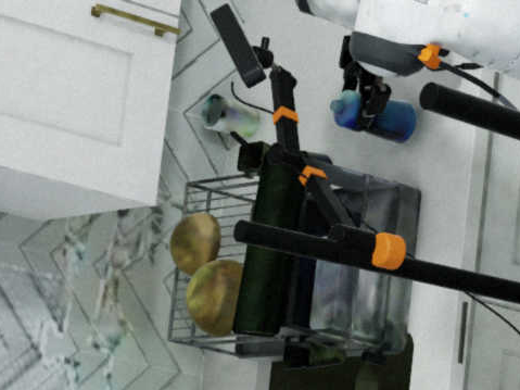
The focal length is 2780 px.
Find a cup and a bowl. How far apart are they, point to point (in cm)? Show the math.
Cup: at (233, 114), depth ~ 481.1 cm
Bowl: at (200, 242), depth ~ 451.4 cm
Gap in the image plane ~ 22.4 cm
Depth gap = 481.1 - 451.4 = 29.7 cm
Distance = sqrt(gap in the image plane**2 + depth gap**2) = sqrt(22.4**2 + 29.7**2) = 37.2 cm
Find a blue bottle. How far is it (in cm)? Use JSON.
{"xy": [344, 109], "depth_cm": 442.6}
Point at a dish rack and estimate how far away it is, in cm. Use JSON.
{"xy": [396, 287], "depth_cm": 441.4}
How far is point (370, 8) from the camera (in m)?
3.78
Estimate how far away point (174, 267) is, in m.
4.80
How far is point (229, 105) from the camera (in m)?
4.81
